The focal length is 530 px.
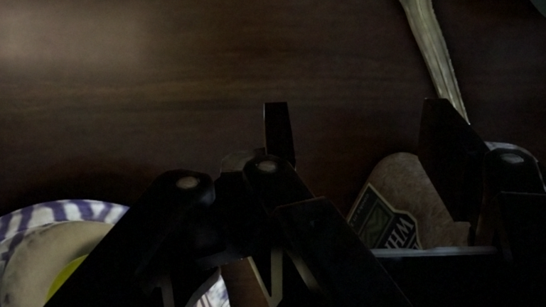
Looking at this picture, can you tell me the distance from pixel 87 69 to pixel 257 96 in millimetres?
89

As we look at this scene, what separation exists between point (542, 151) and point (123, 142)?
0.820ft

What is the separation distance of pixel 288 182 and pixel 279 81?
179mm

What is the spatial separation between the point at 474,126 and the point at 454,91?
0.028 metres

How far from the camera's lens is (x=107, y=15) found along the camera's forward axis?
266 mm

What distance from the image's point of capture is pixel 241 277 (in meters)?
0.323

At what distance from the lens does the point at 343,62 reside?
0.958 feet

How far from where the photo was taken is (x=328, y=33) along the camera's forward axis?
28.6 cm

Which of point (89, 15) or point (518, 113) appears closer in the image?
point (89, 15)

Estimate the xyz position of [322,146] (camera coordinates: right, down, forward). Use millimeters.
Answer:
(28, -4, 305)

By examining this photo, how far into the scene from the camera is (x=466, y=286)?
0.092 metres

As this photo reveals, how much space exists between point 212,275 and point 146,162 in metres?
0.177

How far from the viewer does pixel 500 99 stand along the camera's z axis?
313mm

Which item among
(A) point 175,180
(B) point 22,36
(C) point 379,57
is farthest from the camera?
(C) point 379,57

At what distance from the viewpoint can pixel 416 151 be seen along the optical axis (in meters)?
0.315

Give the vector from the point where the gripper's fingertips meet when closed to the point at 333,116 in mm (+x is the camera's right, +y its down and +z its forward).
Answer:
(9, -12, 129)

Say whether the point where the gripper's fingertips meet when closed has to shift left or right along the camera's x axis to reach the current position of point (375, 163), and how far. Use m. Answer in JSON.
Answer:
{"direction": "right", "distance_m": 0.034}

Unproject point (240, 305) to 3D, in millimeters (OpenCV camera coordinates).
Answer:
(-20, 94, 329)

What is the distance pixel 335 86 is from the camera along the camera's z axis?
0.969 feet

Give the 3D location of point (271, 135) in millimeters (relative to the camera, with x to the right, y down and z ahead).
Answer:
(0, -5, 144)

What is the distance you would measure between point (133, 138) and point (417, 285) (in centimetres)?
22.1

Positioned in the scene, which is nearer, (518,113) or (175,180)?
(175,180)

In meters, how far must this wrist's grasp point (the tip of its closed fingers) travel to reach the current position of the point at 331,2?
0.130

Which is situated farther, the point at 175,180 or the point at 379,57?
the point at 379,57

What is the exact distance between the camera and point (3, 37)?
0.860ft

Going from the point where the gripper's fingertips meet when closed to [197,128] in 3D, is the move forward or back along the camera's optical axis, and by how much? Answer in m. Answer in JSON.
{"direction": "forward", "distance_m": 0.119}

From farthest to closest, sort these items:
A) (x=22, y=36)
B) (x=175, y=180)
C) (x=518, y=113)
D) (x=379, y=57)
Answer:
(x=518, y=113), (x=379, y=57), (x=22, y=36), (x=175, y=180)
